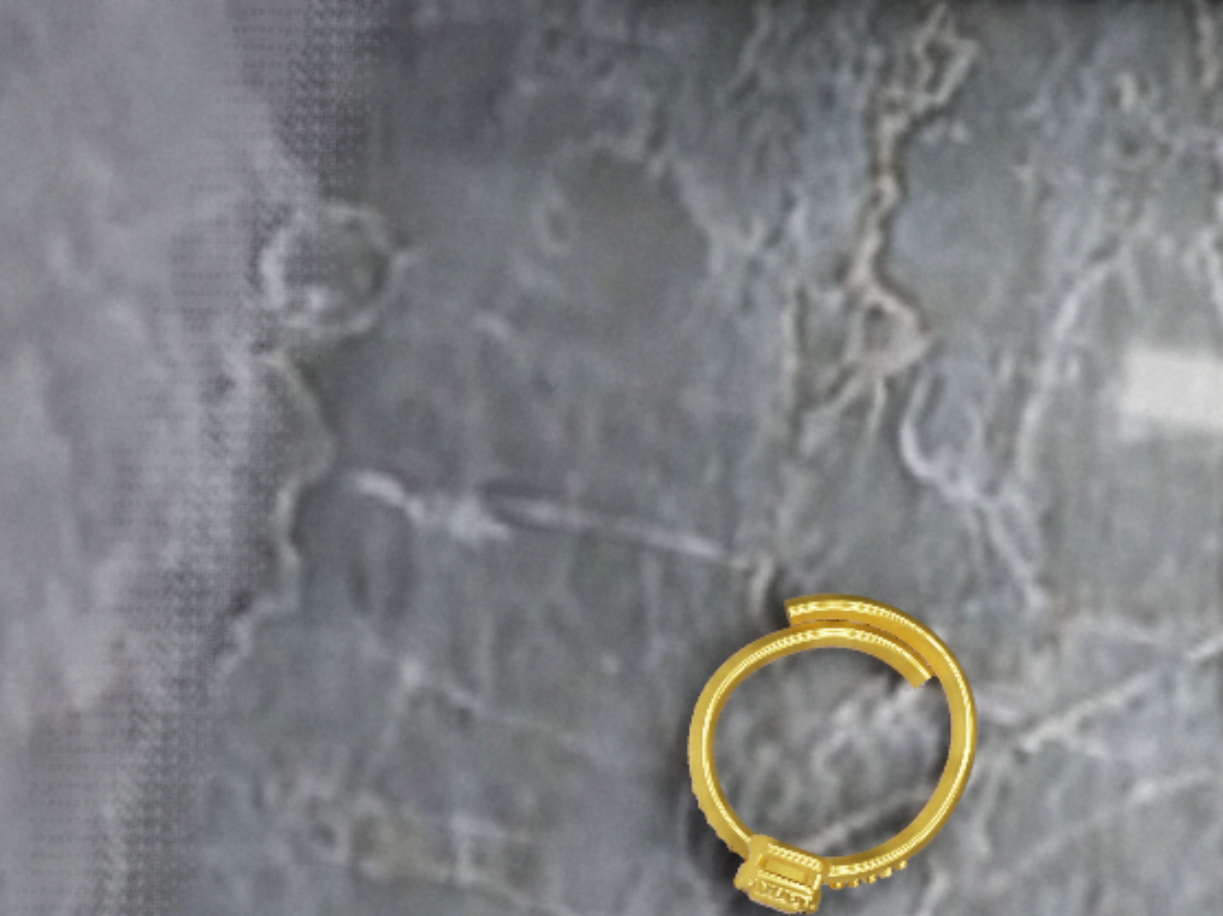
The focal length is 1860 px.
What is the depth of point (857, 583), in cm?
14.3
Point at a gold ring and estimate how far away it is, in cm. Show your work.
Location: (776, 870)
Edges: (732, 849), (938, 637)
Span in pixels = sqrt((938 - 732)^2 + (849 - 637)^2) = 296 px
True span ≈ 2.2 cm
Depth = focal length * true span / span in pixels = 1860 * 2.2 / 296 = 13.8 cm
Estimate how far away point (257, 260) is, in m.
0.15
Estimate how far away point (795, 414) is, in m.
0.14
